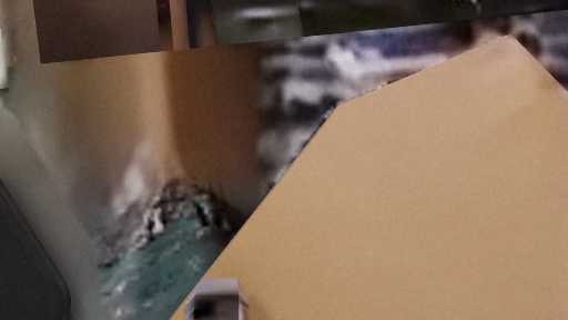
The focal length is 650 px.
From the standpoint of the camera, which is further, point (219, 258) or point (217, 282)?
point (219, 258)

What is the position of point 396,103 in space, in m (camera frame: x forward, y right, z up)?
(0.177, 0.030, 0.015)

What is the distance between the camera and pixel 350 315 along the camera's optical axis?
6.68 inches

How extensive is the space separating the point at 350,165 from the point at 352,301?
0.036 m

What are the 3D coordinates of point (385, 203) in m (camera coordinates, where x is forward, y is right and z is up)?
(0.174, 0.027, -0.012)

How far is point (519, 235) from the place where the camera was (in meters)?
0.176

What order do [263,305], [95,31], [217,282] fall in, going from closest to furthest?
[217,282], [263,305], [95,31]

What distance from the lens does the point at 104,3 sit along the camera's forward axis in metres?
0.960

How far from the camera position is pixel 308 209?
172 mm

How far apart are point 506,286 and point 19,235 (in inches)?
4.94

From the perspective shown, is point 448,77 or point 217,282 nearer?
point 217,282

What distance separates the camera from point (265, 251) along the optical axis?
17.0 centimetres

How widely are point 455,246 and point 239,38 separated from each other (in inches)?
12.62

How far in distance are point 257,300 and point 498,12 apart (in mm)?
398

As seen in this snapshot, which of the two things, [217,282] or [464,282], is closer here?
[217,282]

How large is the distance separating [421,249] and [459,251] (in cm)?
1.1

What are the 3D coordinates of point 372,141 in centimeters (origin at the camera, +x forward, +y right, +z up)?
(17.5, 2.4, 0.5)

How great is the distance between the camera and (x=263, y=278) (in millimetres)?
169

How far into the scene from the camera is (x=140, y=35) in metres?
0.960

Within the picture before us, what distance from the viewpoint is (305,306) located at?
0.555ft

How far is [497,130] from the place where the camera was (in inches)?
7.03

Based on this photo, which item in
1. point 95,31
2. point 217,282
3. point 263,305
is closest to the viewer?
point 217,282

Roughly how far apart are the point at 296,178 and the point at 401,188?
28mm
